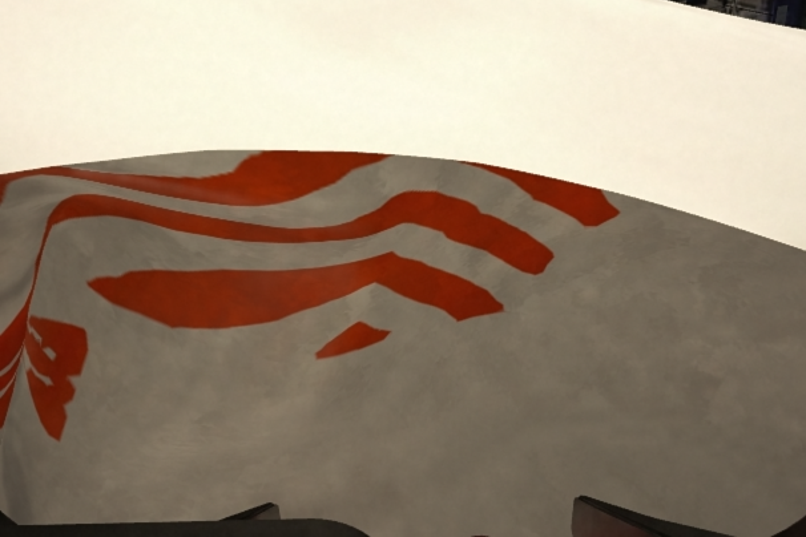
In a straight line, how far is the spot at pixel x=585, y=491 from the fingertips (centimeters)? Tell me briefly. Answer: Roughly 13.0 centimeters.
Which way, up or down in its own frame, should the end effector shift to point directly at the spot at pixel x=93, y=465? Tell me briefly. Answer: Go down.
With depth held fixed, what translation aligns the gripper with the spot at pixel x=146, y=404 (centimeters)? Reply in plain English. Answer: 8.7 centimeters to the left and 0.2 centimeters up, then it's aligned.
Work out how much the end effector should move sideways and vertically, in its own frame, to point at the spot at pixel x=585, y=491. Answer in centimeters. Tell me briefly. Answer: Move 6.9 centimeters to the right and 7.9 centimeters down.
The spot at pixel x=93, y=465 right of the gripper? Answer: no
